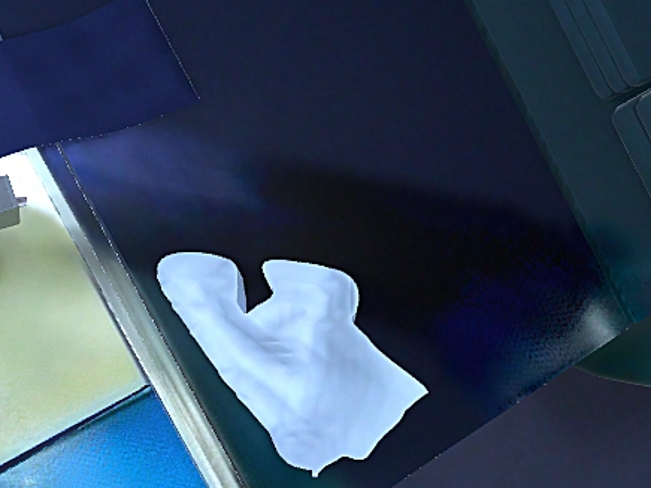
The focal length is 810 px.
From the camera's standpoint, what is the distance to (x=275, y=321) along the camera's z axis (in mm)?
1269

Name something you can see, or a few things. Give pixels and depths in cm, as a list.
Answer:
- pale fabric [324,361]: 125.3 cm

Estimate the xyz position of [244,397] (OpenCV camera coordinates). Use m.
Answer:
(-0.132, 0.244, 1.274)

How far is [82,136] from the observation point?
1241 millimetres

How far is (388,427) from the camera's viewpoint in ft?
3.96

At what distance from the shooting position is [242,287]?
51.12 inches

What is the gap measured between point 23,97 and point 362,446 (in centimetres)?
72.8

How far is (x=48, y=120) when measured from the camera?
121.8cm

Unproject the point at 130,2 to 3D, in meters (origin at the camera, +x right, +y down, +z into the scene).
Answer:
(-0.317, -0.388, 1.304)

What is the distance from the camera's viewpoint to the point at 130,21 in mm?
1298

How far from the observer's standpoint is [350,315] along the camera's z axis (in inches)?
50.50

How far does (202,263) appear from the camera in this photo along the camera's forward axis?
50.34 inches
